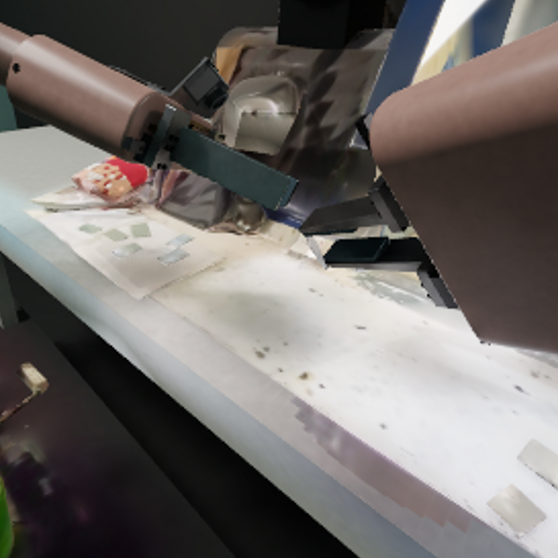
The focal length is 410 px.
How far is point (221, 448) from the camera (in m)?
1.072
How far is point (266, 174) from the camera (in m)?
0.245
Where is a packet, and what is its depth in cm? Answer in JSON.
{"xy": [109, 174], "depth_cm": 56.3}
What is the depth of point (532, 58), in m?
0.125
